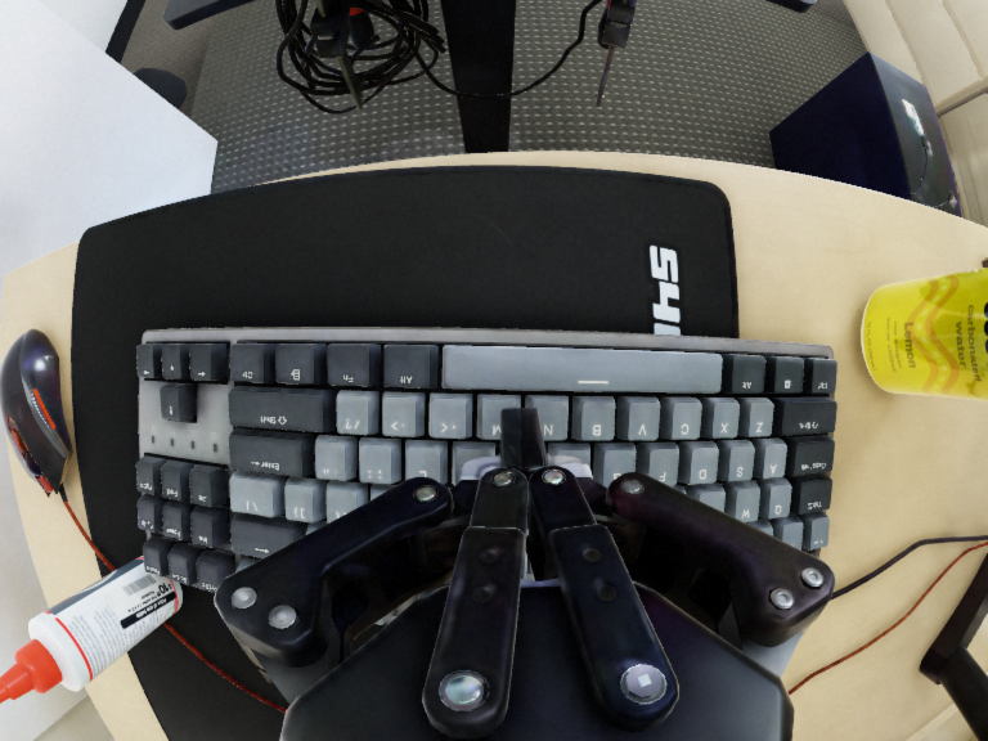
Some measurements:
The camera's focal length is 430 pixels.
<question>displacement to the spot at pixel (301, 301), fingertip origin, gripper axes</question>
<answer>3.9 inches to the left, 1.3 inches up, 2.3 inches forward</answer>
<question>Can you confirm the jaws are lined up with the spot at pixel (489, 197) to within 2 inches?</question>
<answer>No</answer>
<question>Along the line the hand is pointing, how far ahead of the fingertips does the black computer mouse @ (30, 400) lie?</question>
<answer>0.6 inches</answer>
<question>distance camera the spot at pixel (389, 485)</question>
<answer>6.6 inches</answer>
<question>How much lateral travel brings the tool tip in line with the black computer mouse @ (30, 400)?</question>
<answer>12.2 inches to the left</answer>
